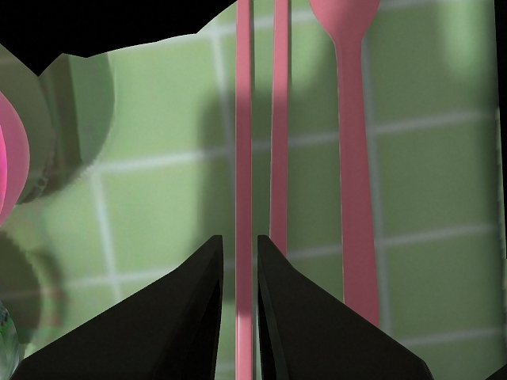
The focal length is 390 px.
Q1. Suppose you drive the end effector forward by 10 millimetres. Would you still come up short of the pink fork? Yes or no?
A1. Yes.

Q2. Suppose you drive the end effector forward by 67 millimetres. Would you still come up short of the pink chopstick at (278, 58)? Yes or no?
A2. No.

Q3. Suppose you drive the end effector forward by 200 millimetres. Would you still come up short of pixel (502, 40)? Yes or no?
A3. Yes.

Q4. Suppose you drive the end effector forward by 40 millimetres. Would you still come up short of pixel (272, 171)? Yes or no?
A4. No.

Q5. Suppose you drive the end effector forward by 48 millimetres. Would you still come up short of pixel (240, 163)? Yes or no?
A5. No.

Q6. Tell me the sideways offset of the pink fork relative to the end effector. (in millimeters)
A6. 40 millimetres right.

Q7. left or right of the jaws: the pink chopstick at (278, 58)
A7. Right.

